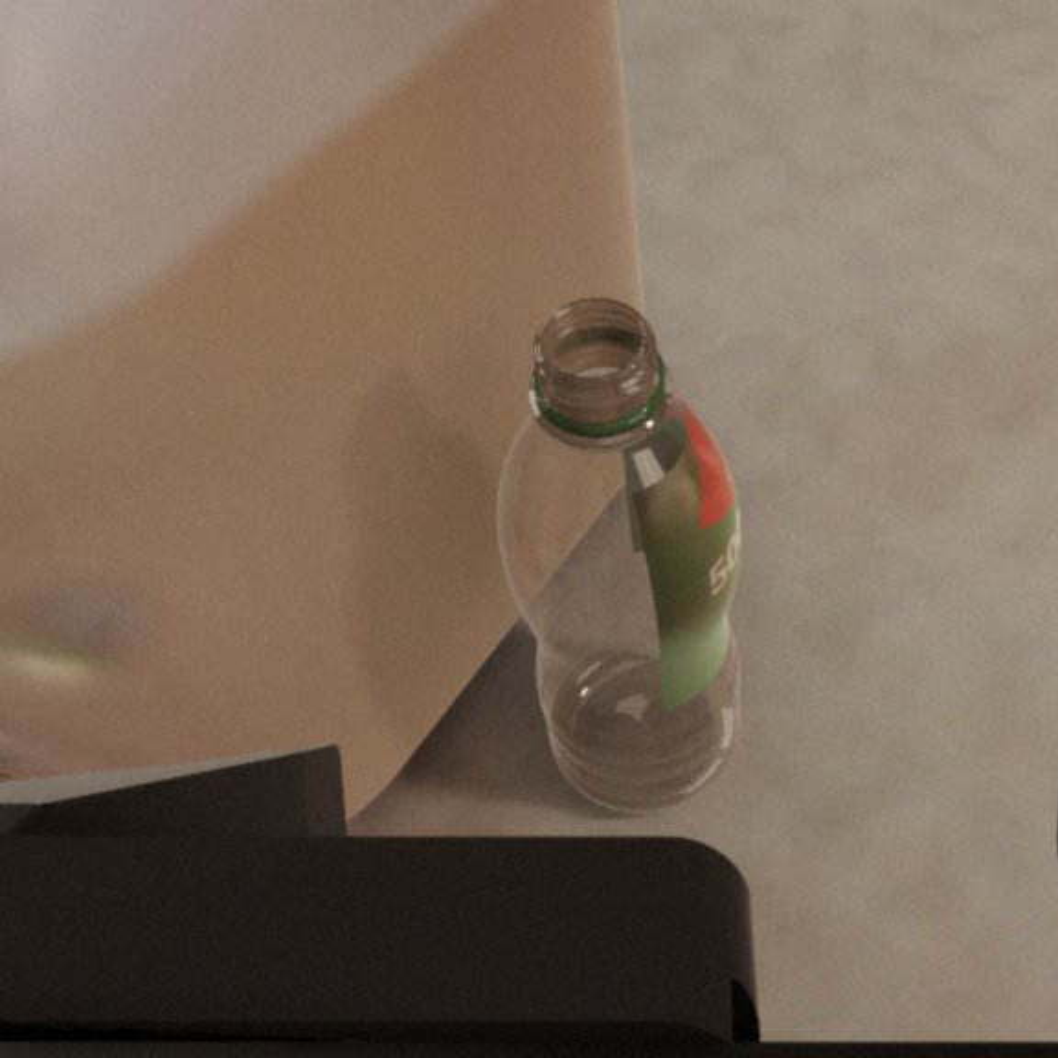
**Question:** How far should the jaws open to grab the clear plastic bottle? Report lengths in centimeters. A rough figure will do.
**Answer:** Around 6cm across.

